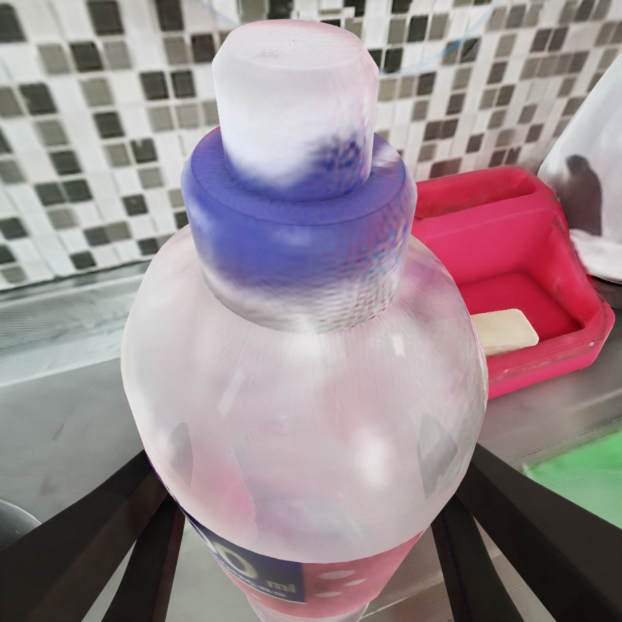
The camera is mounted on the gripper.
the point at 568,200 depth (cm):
33.0
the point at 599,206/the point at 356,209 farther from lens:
point at 599,206
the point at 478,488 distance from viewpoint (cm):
7.6
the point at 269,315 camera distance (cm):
4.9
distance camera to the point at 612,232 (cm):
30.3
